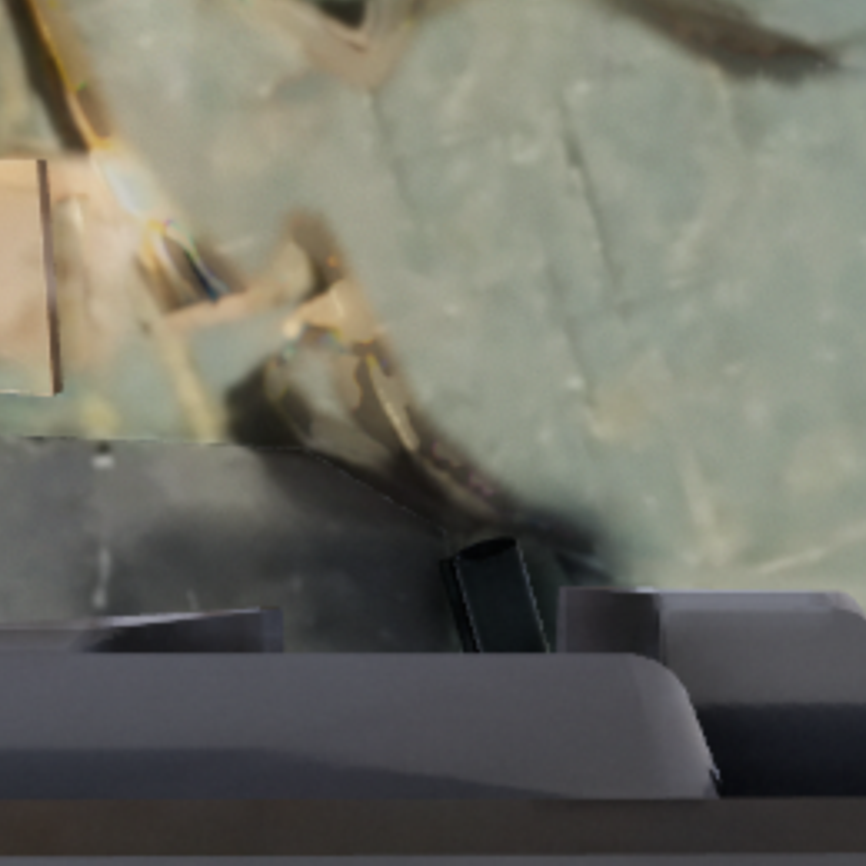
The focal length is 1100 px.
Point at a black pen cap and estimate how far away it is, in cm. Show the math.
Pixel: (471, 584)
Edge pixels: (453, 613), (532, 591)
Apparent span = sqrt((532 - 453)^2 + (613 - 591)^2) = 82 px
Real span: about 1.7 cm
Depth = focal length * real span / apparent span = 1100 * 1.7 / 82 = 22.8 cm
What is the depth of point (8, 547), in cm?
22.9
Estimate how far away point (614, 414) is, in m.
0.228
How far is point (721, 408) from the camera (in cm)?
22.7
